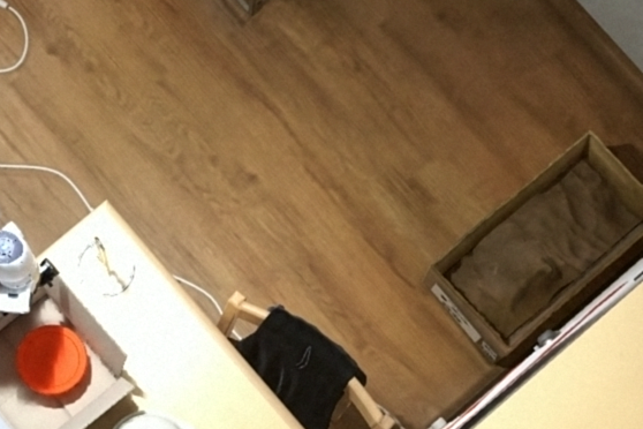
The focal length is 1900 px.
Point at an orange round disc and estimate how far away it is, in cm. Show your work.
Position in the image: (42, 350)
Endpoints: (16, 360), (87, 360)
Size in pixels = 87 - 16 = 71 px
Real size ≈ 15.9 cm
Distance from the camera = focal length × real size / size in pixels = 1900 × 15.9 / 71 = 425.5 cm
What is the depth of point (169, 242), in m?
5.17
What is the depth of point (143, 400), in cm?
433.2
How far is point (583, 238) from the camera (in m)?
5.04
